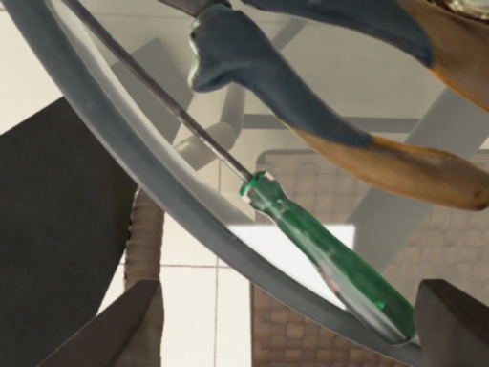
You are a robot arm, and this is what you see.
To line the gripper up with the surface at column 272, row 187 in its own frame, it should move 2 mm right and 11 mm down.
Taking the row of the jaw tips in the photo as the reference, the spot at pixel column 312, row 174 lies above it.
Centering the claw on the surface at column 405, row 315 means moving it 59 mm right and 68 mm down.
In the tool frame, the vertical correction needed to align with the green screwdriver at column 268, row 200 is 15 mm down.
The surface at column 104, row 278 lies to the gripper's left.
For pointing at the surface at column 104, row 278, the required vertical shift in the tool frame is down.
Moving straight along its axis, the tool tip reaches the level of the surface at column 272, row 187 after 79 mm.
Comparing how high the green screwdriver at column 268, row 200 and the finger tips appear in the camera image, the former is higher.
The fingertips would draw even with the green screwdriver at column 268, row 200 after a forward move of 76 mm.
